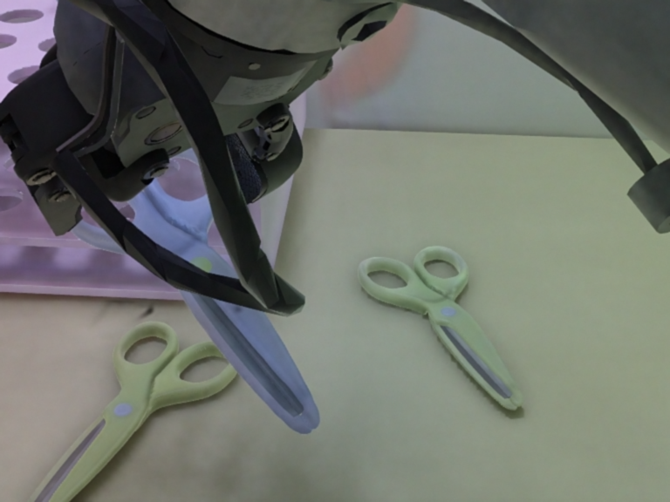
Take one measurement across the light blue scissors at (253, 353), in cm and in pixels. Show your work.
Actual size ≈ 1.9 cm
Edge pixels: (234, 368), (279, 335)
Apparent size = √((279 − 234)² + (368 − 335)²) = 56 px
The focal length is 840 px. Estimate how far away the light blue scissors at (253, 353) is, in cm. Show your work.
Distance = focal length × actual size ÷ apparent size = 840 × 1.9 ÷ 56 = 28.5 cm
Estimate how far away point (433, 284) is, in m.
0.461
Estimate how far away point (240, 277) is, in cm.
14.5
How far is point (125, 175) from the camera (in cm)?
24.0
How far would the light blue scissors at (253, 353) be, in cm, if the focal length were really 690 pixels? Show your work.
Distance = focal length × actual size ÷ apparent size = 690 × 1.9 ÷ 56 = 23.4 cm
